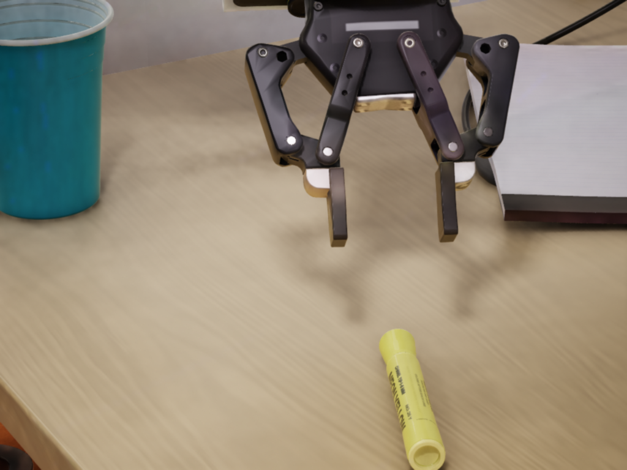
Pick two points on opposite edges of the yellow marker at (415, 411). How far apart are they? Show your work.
Actual span ≈ 1.7 cm
Endpoints: (398, 416), (432, 407)
Span in the image = √((432 - 398)² + (416 - 407)²) = 35 px
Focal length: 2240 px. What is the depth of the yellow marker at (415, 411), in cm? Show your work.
Distance = focal length · actual span / span in the image = 2240 · 1.7 / 35 = 108.8 cm
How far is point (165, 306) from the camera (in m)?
1.214
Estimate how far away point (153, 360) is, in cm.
115.6
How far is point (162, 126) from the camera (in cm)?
145.9
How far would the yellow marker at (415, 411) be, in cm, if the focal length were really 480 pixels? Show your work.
Distance = focal length · actual span / span in the image = 480 · 1.7 / 35 = 23.3 cm
